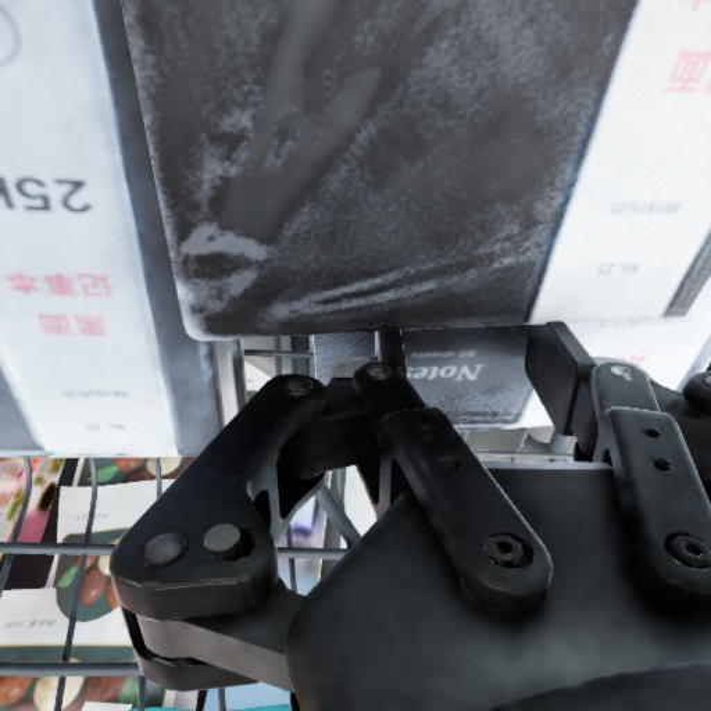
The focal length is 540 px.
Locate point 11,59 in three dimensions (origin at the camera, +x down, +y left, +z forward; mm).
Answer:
(-59, 68, 107)

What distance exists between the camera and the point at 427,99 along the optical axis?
108 mm

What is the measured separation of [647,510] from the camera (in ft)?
0.258

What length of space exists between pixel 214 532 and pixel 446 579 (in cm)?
3.4

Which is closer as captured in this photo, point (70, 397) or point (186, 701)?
point (70, 397)

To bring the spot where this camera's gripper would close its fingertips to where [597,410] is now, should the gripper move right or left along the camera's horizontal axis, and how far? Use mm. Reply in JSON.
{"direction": "right", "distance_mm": 18}

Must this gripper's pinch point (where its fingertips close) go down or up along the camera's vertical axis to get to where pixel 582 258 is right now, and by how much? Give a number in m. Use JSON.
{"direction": "up", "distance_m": 0.019}

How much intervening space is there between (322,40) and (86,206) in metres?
0.070

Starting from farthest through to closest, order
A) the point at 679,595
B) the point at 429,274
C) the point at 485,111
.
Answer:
1. the point at 429,274
2. the point at 485,111
3. the point at 679,595

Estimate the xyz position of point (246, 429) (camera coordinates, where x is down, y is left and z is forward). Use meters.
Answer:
(0.014, 0.021, 0.104)

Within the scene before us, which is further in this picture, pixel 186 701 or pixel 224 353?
pixel 186 701

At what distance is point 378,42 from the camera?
100 millimetres

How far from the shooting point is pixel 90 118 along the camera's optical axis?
115mm

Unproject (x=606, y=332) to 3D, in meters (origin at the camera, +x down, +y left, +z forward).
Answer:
(-0.007, -0.081, 0.174)

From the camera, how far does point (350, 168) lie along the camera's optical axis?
4.53 inches

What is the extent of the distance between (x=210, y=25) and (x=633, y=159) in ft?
0.309

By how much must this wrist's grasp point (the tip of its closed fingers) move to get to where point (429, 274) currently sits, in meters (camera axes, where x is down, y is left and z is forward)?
(-0.014, 0.015, -0.034)

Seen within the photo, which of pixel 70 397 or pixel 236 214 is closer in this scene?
pixel 236 214

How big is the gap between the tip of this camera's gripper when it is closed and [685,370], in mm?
87

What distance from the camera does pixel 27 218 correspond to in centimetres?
13.0

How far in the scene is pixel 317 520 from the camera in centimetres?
48.5

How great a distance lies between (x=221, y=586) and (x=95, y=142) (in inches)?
3.90

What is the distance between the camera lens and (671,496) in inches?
3.20

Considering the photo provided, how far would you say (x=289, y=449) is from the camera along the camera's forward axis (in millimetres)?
119

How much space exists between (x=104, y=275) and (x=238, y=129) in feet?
0.200

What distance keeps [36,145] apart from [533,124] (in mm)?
108

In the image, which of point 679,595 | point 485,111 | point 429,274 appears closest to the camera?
point 679,595
